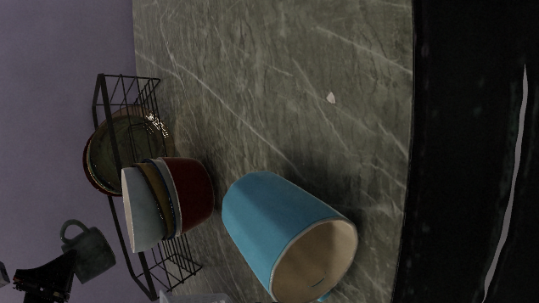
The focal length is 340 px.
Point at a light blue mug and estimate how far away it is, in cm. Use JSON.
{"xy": [260, 225], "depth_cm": 24.5}
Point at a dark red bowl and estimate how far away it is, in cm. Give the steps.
Location: (193, 172)
Opposite edges: (180, 157), (197, 225)
Apparent span = √((197 - 180)² + (225 - 157)²) = 70 px
True span ≈ 9.9 cm
Distance = focal length × true span / apparent span = 340 × 9.9 / 70 = 48.1 cm
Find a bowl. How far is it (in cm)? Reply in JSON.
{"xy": [142, 204], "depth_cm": 39.4}
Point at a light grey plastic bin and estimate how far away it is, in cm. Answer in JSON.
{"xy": [185, 301], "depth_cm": 47.9}
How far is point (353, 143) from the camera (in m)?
0.244
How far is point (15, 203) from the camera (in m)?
0.655
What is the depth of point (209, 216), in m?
0.476
